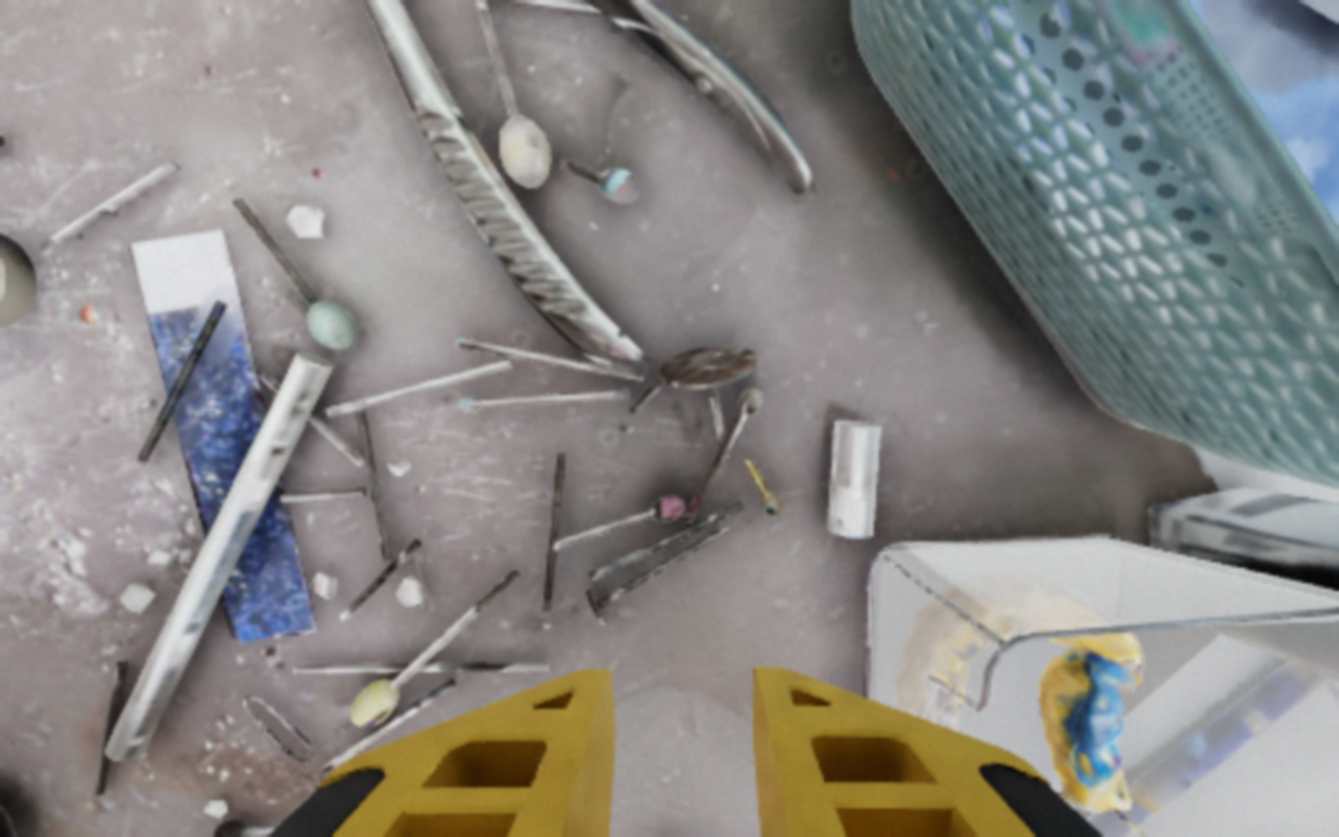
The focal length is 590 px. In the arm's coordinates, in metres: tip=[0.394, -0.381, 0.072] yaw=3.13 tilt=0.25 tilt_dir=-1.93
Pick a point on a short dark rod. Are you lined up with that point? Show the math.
Short dark rod: pixel (194, 357)
Spot straight below the gripper: (662, 543)
Error right in the image ≈ -0.113 m
Error up in the image ≈ 0.051 m
Image right, in the arm's axes = (cos(yaw), sin(yaw)) = (cos(3.13), sin(3.13)) = (-1.000, 0.012)
Image up, in the arm's axes = (-sin(yaw), cos(yaw)) = (-0.012, -1.000)
Move = error right × image right + error up × image up = -0.113 × (-1.000, 0.012) + 0.051 × (-0.012, -1.000) = (0.112, -0.052) m
Goal = tip + move = (0.394, -0.381) + (0.112, -0.052) = (0.506, -0.433) m
Length of the move = √(0.112² + (-0.052)²) = 0.123 m
Lined up (within 0.02 m)? 0.123 ≥ 0.02, so no
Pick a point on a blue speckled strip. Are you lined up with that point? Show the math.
Blue speckled strip: pixel (220, 409)
Spot straight below the gripper: (662, 543)
Error right in the image ≈ -0.110 m
Error up in the image ≈ 0.038 m
Image right, in the arm's axes = (cos(yaw), sin(yaw)) = (cos(3.13), sin(3.13)) = (-1.000, 0.012)
Image up, in the arm's axes = (-sin(yaw), cos(yaw)) = (-0.012, -1.000)
Move = error right × image right + error up × image up = -0.110 × (-1.000, 0.012) + 0.038 × (-0.012, -1.000) = (0.110, -0.039) m
Goal = tip + move = (0.394, -0.381) + (0.110, -0.039) = (0.504, -0.420) m
Length of the move = √(0.110² + (-0.039)²) = 0.117 m
Lined up (within 0.02 m)? 0.117 ≥ 0.02, so no
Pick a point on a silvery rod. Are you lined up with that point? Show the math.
Silvery rod: pixel (275, 456)
Spot straight below the gripper: (662, 543)
Error right in the image ≈ -0.093 m
Error up in the image ≈ 0.027 m
Image right, in the arm's axes = (cos(yaw), sin(yaw)) = (cos(3.13), sin(3.13)) = (-1.000, 0.012)
Image up, in the arm's axes = (-sin(yaw), cos(yaw)) = (-0.012, -1.000)
Move = error right × image right + error up × image up = -0.093 × (-1.000, 0.012) + 0.027 × (-0.012, -1.000) = (0.093, -0.028) m
Goal = tip + move = (0.394, -0.381) + (0.093, -0.028) = (0.487, -0.409) m
Length of the move = √(0.093² + (-0.028)²) = 0.097 m
Lined up (within 0.02 m)? 0.097 ≥ 0.02, so no
